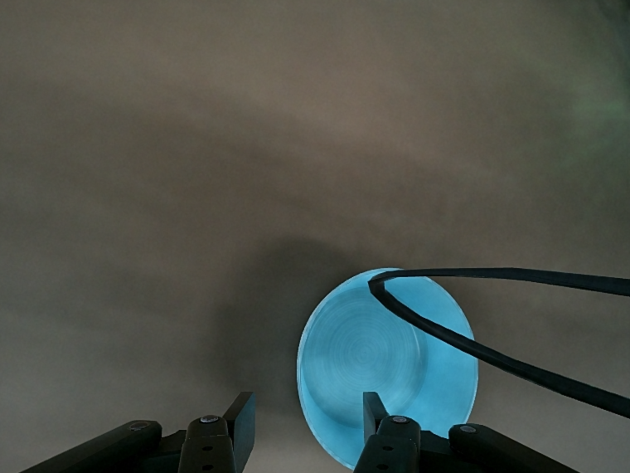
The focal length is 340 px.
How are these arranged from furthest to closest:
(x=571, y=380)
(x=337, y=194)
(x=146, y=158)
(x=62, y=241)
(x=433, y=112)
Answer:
(x=433, y=112)
(x=337, y=194)
(x=146, y=158)
(x=62, y=241)
(x=571, y=380)

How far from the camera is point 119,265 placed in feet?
0.710

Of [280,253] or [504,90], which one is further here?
[504,90]

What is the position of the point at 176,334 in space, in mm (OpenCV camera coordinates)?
(-89, 63, 219)

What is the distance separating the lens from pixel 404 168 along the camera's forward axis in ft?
0.931

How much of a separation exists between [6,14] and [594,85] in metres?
0.516

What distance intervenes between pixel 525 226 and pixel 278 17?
0.277 m

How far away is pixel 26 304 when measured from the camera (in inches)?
7.88

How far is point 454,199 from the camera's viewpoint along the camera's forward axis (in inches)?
11.52

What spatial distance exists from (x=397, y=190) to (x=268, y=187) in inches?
4.14

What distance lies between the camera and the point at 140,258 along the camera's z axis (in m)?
0.220

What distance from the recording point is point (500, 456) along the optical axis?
0.276ft

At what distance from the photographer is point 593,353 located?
30.8 centimetres

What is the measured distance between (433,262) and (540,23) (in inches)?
11.35

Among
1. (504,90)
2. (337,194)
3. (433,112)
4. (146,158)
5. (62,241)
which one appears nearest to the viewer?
(62,241)

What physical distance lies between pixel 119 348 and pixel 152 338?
0.75 inches

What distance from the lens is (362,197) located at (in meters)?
0.270

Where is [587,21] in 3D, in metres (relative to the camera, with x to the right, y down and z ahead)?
(0.298, -0.234, 0.375)

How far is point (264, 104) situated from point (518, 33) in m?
0.277

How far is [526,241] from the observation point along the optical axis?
0.307 m

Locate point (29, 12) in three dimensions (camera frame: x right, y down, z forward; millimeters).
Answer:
(-188, -147, 224)

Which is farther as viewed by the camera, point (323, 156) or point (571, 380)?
point (323, 156)
